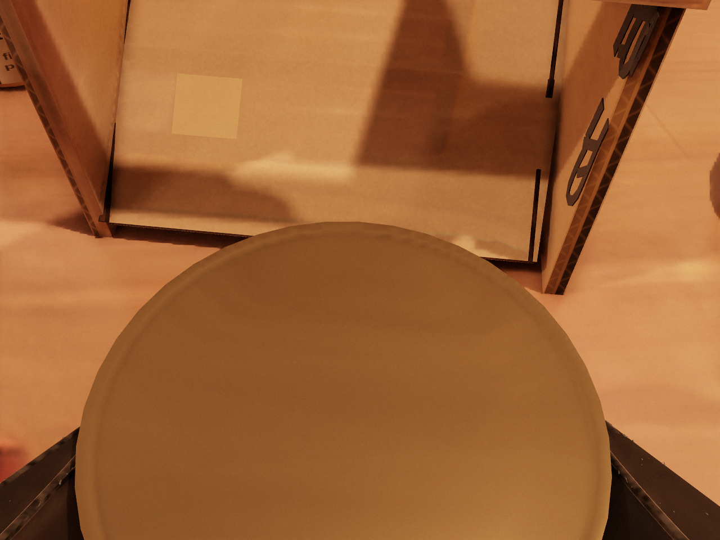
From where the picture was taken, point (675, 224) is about 249 millimetres away.
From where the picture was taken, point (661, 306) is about 232 millimetres away.
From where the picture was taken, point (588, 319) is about 229 millimetres away.
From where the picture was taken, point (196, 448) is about 96 millimetres away.
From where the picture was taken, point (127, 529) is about 90 millimetres away.
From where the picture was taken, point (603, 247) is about 244 millimetres away.
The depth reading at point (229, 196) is 234 millimetres.
